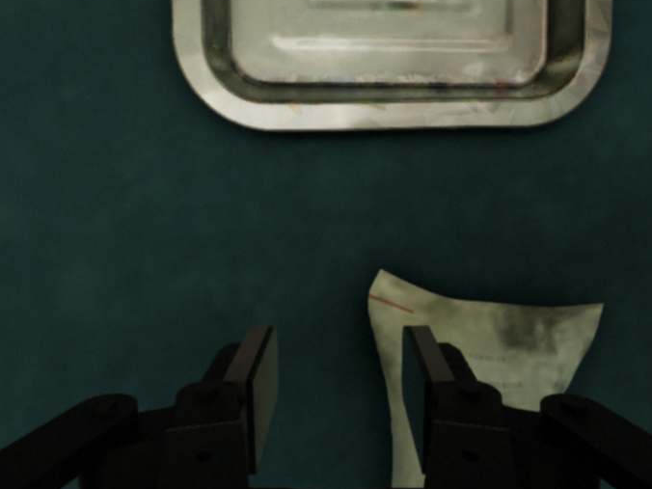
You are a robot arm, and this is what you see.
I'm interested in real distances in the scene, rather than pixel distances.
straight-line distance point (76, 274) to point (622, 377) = 26 cm
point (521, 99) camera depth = 23 cm
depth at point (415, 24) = 24 cm
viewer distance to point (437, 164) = 25 cm
